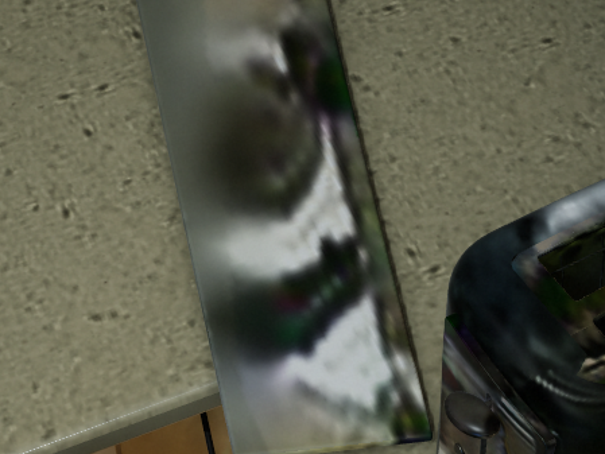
Checking: how far is the spot at column 493, row 49 from the reflective rectangular slab at column 244, row 143 in m? Answer: 0.20 m
Is the spot at column 241, row 364 out past 0.67 m from the camera? Answer: Yes
distance from the spot at column 241, row 364 to the spot at column 107, row 233 in m? Answer: 0.14 m
So how far away from us is the spot at column 113, row 420 in this picture in m? Answer: 1.30 m
what depth is the reflective rectangular slab at column 244, row 143 at
[m] Answer: 1.42 m
What is the distance between the camera and the spot at column 111, row 147 in m? Answer: 1.43 m
Quick one: depth of the spot at column 107, row 233 in m? Answer: 1.39 m
From the camera, how far is the spot at column 61, row 402 in m? Answer: 1.31 m
